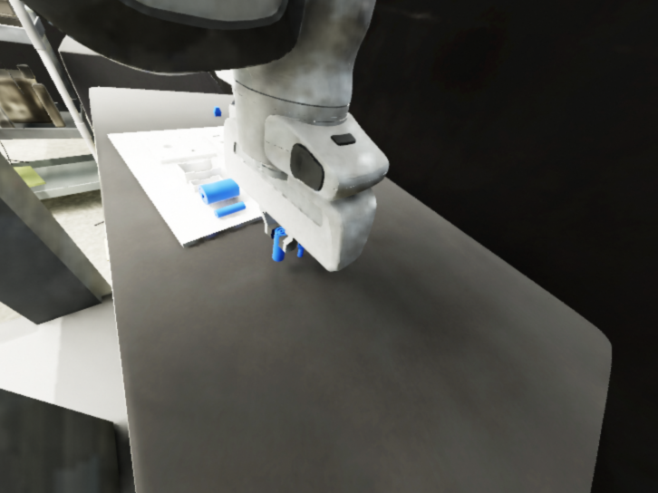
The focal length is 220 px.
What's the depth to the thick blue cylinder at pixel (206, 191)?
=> 343 mm, roughly.
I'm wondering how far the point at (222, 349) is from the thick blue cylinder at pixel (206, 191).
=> I'd say 242 mm.
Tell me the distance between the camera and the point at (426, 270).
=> The point at (426, 270) sits about 388 mm away.
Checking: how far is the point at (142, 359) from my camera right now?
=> 207 mm, roughly.
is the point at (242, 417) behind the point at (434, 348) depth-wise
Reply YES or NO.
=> NO.
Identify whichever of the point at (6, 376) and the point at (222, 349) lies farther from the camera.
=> The point at (6, 376) sits farther back.
